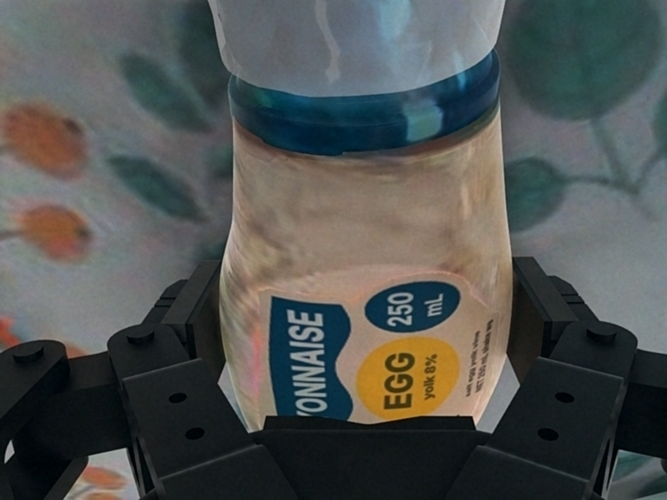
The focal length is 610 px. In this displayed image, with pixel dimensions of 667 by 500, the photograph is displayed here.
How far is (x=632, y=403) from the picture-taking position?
104 millimetres

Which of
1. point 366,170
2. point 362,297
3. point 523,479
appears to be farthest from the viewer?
point 362,297

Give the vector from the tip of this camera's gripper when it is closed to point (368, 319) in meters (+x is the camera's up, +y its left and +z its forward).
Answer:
(-0.003, 0.001, -0.035)

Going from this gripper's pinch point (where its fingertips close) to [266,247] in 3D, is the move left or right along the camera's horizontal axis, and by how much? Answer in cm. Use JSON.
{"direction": "left", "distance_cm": 2.0}

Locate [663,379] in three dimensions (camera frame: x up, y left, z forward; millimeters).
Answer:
(-22, -56, 104)

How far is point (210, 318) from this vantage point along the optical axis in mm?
133

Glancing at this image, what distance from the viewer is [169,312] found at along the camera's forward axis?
124mm

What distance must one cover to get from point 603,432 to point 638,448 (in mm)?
39

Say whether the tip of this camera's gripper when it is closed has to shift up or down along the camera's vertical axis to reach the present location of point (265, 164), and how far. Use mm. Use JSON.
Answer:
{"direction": "up", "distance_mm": 25}

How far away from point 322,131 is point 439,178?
22mm

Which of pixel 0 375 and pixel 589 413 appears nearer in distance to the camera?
pixel 589 413

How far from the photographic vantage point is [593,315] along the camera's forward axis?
126mm

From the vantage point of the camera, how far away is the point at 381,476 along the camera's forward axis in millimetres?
78

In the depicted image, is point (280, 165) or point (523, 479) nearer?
point (523, 479)

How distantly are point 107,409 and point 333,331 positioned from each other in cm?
4.5

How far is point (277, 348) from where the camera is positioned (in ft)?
0.426

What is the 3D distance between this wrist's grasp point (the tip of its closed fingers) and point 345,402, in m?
0.029

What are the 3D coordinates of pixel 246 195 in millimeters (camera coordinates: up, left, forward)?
(10, 15, 107)

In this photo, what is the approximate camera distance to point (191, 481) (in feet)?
0.217

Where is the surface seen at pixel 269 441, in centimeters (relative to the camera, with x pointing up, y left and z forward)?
(-2.7, 0.9, 8.5)

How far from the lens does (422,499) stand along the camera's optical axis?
7.4cm

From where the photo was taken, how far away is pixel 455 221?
10.7cm

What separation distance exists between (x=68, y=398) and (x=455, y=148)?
78 millimetres

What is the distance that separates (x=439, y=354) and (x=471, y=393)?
0.067 feet

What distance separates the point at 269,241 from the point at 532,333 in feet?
0.187

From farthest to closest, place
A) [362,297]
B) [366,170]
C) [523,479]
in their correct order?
[362,297] → [366,170] → [523,479]
